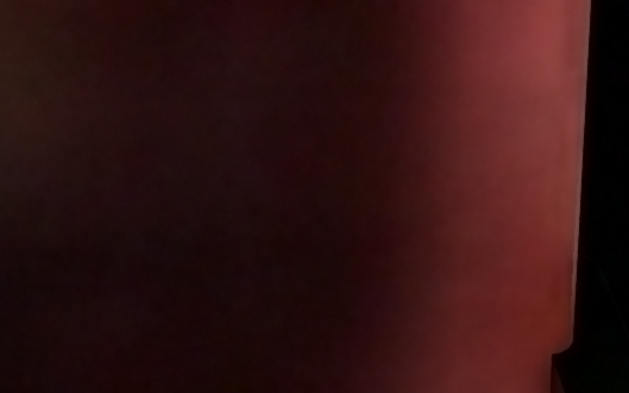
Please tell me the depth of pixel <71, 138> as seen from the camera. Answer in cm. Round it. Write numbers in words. Nine centimetres.
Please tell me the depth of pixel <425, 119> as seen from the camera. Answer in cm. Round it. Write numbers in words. Nine centimetres.
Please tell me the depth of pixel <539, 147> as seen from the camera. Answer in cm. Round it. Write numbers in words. Nine centimetres.
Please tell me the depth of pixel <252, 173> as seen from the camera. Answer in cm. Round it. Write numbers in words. Nine centimetres.
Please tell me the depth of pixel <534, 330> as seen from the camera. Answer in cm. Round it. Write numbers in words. Nine centimetres.
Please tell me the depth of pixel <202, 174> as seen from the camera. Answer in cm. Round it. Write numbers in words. Nine centimetres.
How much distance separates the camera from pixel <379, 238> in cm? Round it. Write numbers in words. Nine centimetres.
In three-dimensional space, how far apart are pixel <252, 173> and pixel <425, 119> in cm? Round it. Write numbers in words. One centimetre.
